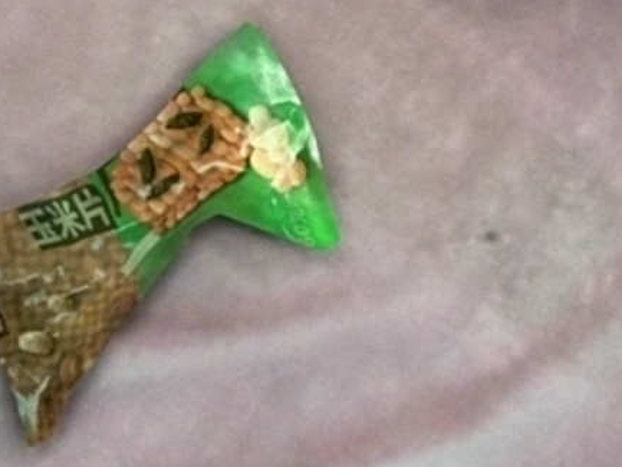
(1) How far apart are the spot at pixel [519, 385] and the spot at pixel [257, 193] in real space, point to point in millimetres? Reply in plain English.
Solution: Just about 143 millimeters.
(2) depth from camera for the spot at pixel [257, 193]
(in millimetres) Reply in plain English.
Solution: It's about 543 millimeters away.
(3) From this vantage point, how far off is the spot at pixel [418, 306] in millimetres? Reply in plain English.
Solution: That's 562 millimeters.
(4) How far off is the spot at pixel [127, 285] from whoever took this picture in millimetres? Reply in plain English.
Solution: 530 millimeters or so.
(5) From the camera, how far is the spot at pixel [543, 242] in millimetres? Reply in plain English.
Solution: The camera is 579 millimeters from the spot at pixel [543, 242].
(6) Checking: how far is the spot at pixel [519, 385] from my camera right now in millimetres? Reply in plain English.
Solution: Approximately 552 millimeters.
